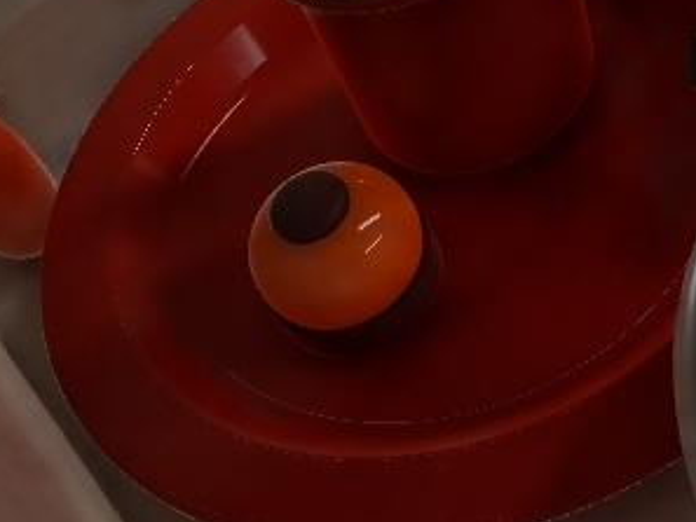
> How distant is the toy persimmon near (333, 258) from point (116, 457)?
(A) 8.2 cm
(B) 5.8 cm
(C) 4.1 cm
A
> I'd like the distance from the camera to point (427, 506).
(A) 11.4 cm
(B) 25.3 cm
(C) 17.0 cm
B
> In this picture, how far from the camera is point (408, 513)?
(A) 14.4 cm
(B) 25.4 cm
B
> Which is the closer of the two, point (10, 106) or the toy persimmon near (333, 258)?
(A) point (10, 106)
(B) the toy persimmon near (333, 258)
B
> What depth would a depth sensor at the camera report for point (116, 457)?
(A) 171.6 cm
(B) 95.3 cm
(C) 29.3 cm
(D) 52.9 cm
C
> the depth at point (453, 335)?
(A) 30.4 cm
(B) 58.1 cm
A
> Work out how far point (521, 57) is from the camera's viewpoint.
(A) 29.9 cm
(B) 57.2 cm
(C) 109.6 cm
A
